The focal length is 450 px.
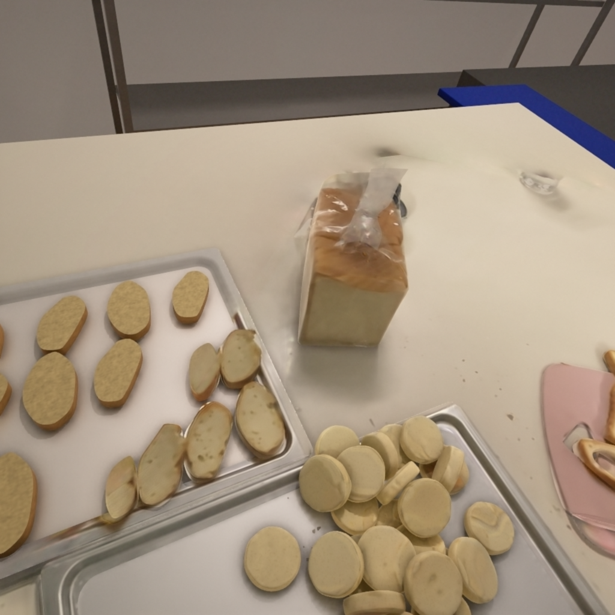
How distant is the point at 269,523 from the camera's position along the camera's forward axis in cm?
44.5

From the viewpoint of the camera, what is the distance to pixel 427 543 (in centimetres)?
43.1

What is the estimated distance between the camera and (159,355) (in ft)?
1.813

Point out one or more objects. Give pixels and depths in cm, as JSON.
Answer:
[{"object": "bread loaf", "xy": [362, 266], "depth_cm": 51.9}, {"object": "pink cutting board", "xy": [592, 390], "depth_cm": 61.5}, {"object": "baguette slice", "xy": [125, 483], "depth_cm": 43.5}, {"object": "bread round", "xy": [491, 536], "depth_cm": 45.7}]

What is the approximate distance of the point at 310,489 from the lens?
17.88 inches

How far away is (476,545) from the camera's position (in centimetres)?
44.1

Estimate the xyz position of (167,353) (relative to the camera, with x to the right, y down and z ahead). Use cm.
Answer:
(-17.5, 5.7, 55.7)

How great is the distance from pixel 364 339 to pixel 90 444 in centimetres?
34.6

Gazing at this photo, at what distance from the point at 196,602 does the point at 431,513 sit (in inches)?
9.03

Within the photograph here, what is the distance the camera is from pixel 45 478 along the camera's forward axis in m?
0.442

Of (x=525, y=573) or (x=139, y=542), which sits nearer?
(x=139, y=542)

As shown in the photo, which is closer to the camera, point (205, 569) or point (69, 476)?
point (205, 569)

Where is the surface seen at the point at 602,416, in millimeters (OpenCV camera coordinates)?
(391, 144, 589)

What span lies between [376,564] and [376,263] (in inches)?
12.27

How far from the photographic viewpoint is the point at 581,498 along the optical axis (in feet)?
1.671

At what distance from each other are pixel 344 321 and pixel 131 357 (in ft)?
0.861

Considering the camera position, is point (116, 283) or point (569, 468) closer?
point (569, 468)

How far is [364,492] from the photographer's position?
0.448 meters
